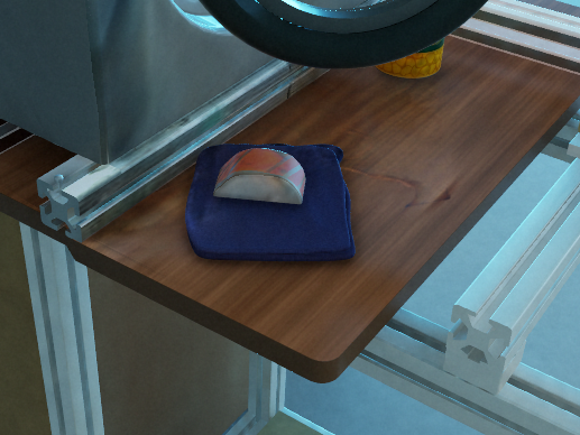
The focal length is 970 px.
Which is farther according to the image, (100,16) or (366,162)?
(366,162)

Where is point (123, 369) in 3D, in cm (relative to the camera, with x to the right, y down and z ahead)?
(-20.0, 18.4, 117.3)

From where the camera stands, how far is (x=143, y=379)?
4.003 ft

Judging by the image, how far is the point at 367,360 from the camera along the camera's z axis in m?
0.648

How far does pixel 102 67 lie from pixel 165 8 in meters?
0.067

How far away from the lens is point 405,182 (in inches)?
29.33

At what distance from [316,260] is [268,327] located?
72 millimetres

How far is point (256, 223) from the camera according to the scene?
674 mm

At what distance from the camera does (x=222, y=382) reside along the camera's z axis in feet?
4.650

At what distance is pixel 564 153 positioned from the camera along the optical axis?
87.7cm

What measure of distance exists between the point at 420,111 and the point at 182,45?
23.7cm

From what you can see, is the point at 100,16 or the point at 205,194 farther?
the point at 205,194

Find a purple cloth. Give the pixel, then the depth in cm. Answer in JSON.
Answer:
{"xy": [327, 221], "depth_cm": 68.3}

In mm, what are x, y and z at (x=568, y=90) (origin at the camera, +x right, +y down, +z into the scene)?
(252, -115, 875)

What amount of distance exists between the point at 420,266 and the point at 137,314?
22.23 inches

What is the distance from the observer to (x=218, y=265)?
2.151 ft

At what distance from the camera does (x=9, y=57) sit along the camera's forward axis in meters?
0.671

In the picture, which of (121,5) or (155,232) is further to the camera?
(155,232)
